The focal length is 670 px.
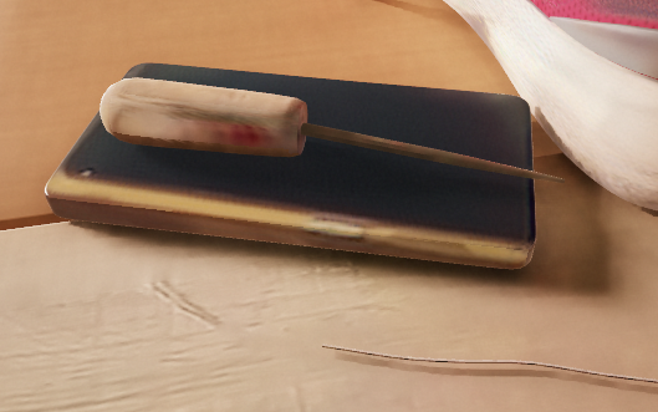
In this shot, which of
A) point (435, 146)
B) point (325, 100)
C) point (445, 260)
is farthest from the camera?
point (325, 100)

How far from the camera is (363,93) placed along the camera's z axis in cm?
25.1

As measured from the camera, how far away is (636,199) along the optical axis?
21.3 centimetres

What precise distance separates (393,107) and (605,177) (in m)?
0.08

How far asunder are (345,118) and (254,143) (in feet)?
0.13

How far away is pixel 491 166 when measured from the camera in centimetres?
21.0

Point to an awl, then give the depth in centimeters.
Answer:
[244,128], 21.4 centimeters

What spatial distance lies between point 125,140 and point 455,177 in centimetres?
11.0

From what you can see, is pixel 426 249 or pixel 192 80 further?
pixel 192 80

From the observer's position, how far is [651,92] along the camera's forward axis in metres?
0.20

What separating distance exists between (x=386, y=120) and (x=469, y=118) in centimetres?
3.0

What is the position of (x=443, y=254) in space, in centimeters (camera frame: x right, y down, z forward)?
(3.5, 1.5, 20.0)

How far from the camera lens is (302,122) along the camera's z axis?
22.1cm

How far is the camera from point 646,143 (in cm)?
20.1

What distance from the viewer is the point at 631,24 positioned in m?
0.20

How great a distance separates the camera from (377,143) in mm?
215

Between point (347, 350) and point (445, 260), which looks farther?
point (445, 260)

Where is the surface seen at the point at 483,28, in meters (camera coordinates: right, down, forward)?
(0.067, -0.077, 0.284)
